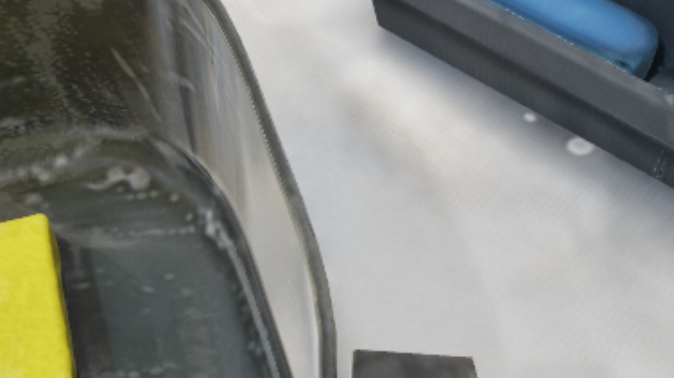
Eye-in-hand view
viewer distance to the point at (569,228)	39.1 centimetres
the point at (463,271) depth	38.0 centimetres
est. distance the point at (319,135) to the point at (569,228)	10.7 centimetres
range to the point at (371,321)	36.9 centimetres
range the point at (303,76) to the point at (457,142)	7.3 centimetres
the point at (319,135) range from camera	41.9 centimetres
